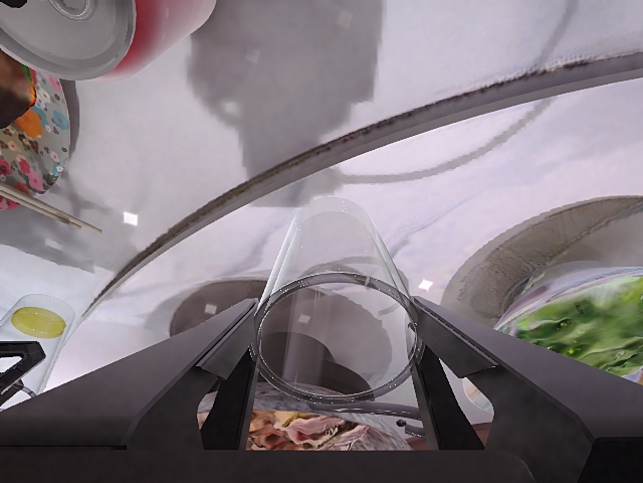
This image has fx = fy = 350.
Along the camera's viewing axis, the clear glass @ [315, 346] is 5.4 in out.
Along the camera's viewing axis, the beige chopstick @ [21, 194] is 10.2 in out.
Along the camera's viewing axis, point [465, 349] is 2.9 in out.
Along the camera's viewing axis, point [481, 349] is 2.8 in out.
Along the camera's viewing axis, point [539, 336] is 11.1 in out.
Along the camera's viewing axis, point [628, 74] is 8.3 in out.
